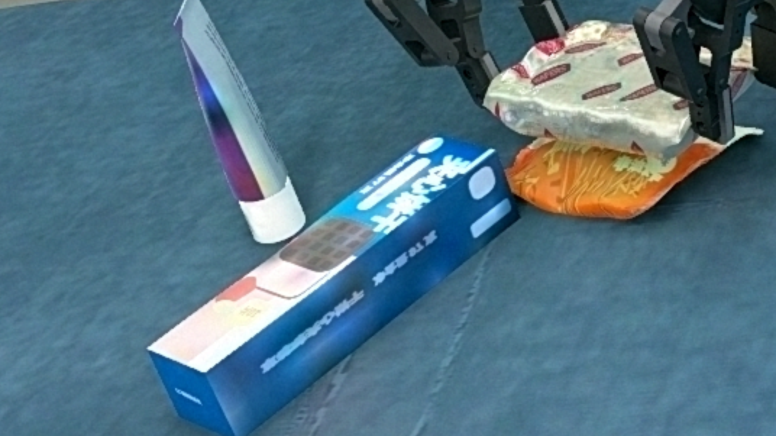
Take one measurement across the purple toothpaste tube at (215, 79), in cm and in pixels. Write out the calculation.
Actual size ≈ 12.6 cm
Edge pixels: (183, 3), (266, 198)
Apparent size = √((266 − 183)² + (198 − 3)²) = 212 px
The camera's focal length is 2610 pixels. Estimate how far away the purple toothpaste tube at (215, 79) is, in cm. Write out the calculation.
Depth = focal length × actual size / apparent size = 2610 × 12.6 / 212 = 155.1 cm
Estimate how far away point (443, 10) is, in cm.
145.2
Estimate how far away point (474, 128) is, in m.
1.575
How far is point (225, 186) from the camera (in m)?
1.614
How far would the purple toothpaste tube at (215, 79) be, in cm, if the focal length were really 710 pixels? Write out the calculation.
Depth = focal length × actual size / apparent size = 710 × 12.6 / 212 = 42.2 cm
